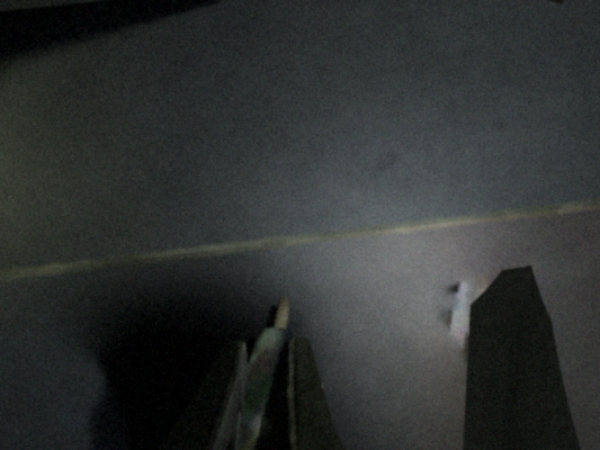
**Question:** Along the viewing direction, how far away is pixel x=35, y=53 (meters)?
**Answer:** Roughly 0.169 metres.

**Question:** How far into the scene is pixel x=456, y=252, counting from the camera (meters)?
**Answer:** Roughly 0.149 metres.

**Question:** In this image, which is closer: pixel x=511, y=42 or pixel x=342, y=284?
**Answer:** Pixel x=342, y=284.

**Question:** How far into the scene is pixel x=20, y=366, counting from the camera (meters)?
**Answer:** Roughly 0.140 metres.

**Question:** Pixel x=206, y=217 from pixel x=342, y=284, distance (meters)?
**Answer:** Roughly 0.057 metres.

